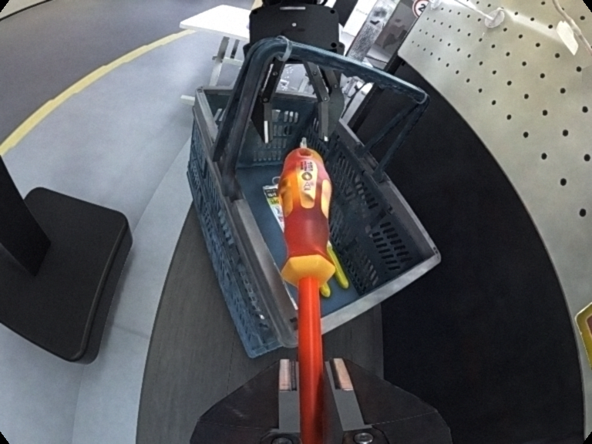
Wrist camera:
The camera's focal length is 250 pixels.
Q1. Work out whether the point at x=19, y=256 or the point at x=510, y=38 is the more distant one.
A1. the point at x=19, y=256

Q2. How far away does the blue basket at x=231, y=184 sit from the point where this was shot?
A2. 18.6 centimetres

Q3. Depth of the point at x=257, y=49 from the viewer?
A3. 12.1 centimetres

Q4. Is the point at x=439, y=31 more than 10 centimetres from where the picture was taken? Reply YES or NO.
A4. YES

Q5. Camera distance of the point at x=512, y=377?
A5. 13.3 centimetres

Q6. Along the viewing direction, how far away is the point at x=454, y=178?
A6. 28.9 centimetres

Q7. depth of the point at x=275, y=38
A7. 12.4 centimetres

